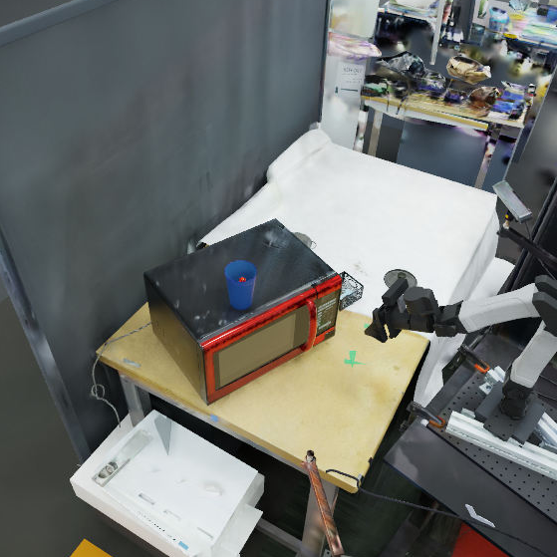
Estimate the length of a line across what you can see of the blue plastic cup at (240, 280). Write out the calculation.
True span: about 13.6 cm
Edge pixels: (240, 260), (240, 309)
Span in pixels = 309 - 260 = 49 px
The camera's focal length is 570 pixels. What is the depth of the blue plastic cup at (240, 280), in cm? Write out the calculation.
Distance from the camera = focal length * true span / span in pixels = 570 * 13.6 / 49 = 158.2 cm
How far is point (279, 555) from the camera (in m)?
2.074
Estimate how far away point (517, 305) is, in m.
1.278
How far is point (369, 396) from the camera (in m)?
1.723
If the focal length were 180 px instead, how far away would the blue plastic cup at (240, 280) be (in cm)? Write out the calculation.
Distance from the camera = focal length * true span / span in pixels = 180 * 13.6 / 49 = 50.0 cm
